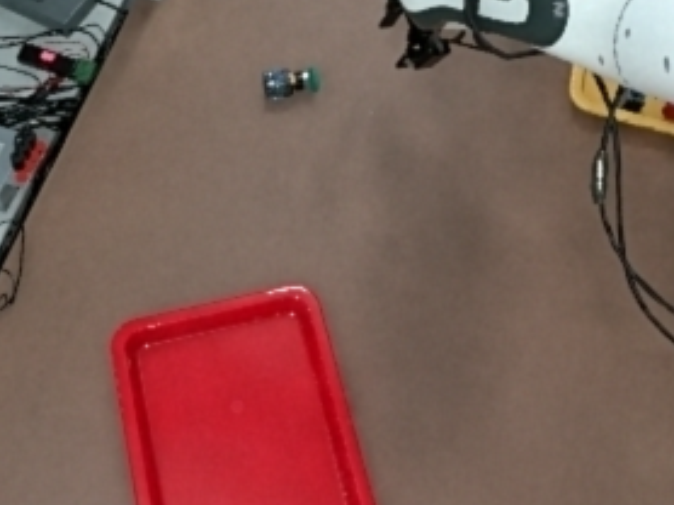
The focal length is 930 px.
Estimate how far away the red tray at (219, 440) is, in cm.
106.8
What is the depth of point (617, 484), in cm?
115.5
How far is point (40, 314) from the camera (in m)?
1.161
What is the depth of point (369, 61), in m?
1.410
